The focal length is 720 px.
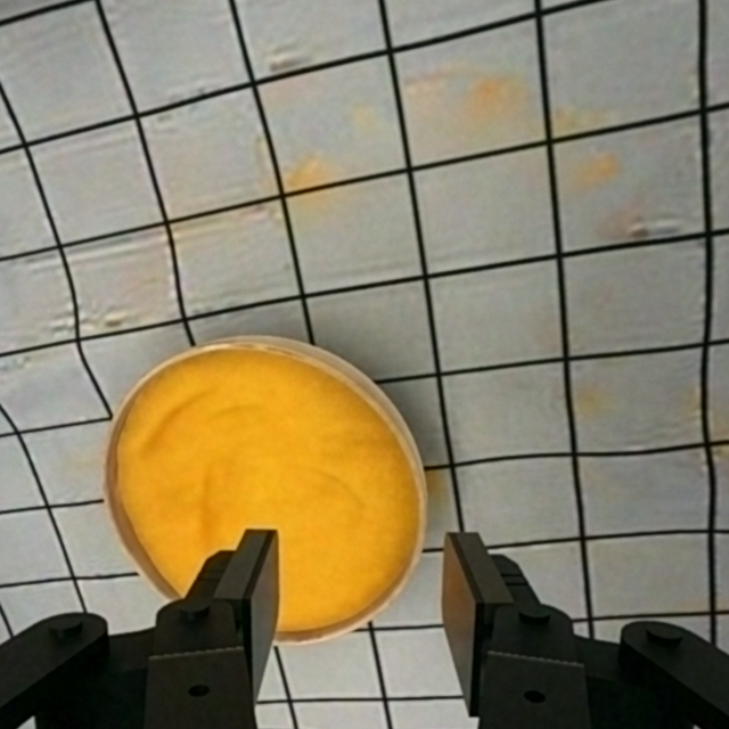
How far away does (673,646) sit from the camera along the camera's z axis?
0.334ft

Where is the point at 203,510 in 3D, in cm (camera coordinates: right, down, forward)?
(-6.1, 5.6, 26.6)

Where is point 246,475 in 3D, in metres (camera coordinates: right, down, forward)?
(-0.043, 0.041, 0.257)

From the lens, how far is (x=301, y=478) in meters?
0.249

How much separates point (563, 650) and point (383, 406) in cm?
13.2

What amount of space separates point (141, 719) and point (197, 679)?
29 mm

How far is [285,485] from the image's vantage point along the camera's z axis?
25.2 cm

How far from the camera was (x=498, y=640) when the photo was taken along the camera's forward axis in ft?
0.337

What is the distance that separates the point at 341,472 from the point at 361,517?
1.9 cm

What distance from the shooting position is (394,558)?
248 millimetres

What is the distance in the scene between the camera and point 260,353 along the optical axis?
0.240 meters

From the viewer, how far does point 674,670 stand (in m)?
0.096

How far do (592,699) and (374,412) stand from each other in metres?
0.141

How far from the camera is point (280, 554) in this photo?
0.257m

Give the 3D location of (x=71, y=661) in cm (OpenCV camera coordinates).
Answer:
(-4.1, 4.2, 9.6)

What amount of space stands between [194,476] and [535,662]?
7.56 inches

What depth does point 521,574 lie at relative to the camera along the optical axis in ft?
0.455
